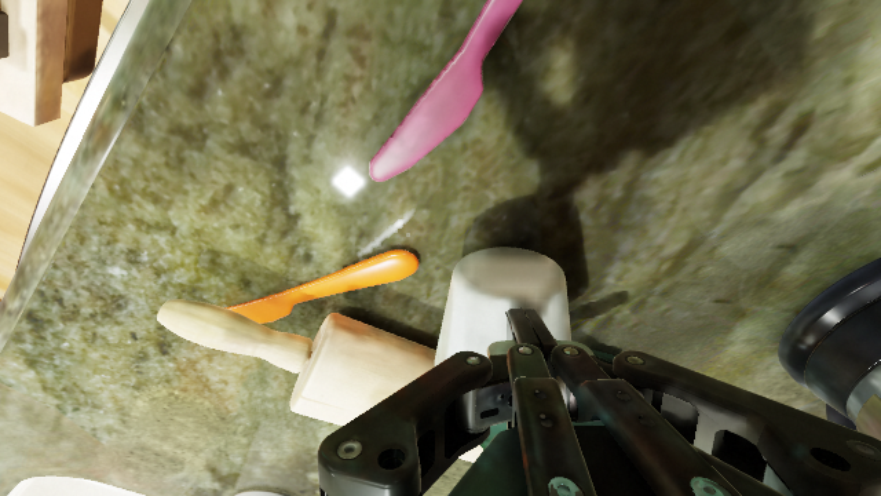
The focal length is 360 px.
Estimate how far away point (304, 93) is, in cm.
16.6
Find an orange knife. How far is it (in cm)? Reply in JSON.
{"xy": [390, 262], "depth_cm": 21.5}
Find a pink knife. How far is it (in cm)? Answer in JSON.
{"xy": [424, 123], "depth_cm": 17.1}
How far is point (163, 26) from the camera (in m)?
0.15
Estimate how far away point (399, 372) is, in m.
0.22
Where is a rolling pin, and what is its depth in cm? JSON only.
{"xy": [361, 352], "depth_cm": 21.5}
